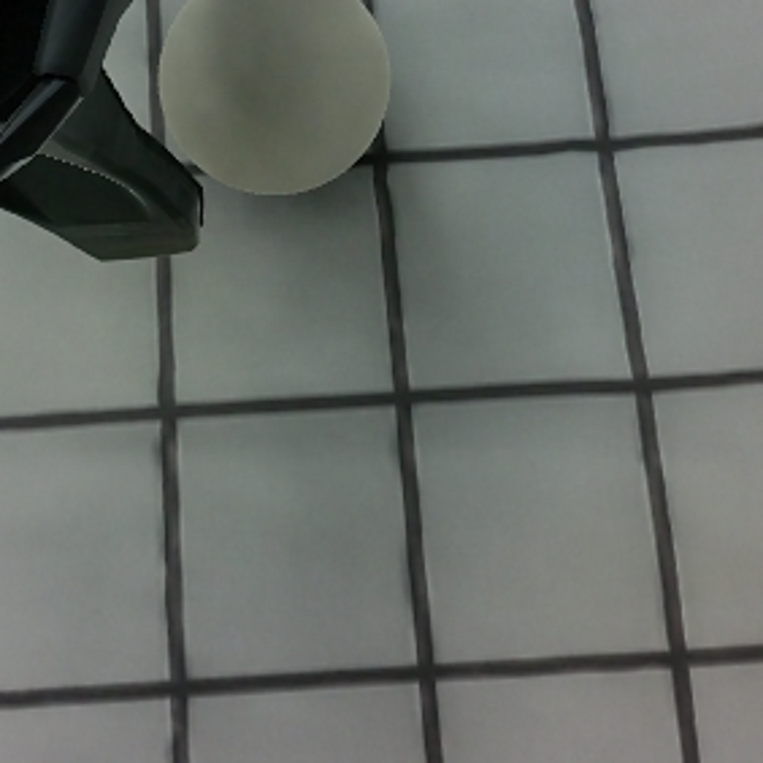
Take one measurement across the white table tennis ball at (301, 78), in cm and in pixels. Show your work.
Physical span ~ 3.9 cm
Endpoints: (160, 78), (388, 78)
Apparent span = 388 - 160 = 228 px
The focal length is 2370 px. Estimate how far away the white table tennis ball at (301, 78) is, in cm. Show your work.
Distance from the camera = focal length * physical span / apparent span = 2370 * 3.9 / 228 = 40.5 cm
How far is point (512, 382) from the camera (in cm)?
40.0
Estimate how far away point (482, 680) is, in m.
0.376
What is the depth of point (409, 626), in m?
0.381
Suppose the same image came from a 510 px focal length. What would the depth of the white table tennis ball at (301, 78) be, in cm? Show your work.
Distance from the camera = focal length * physical span / apparent span = 510 * 3.9 / 228 = 8.7 cm
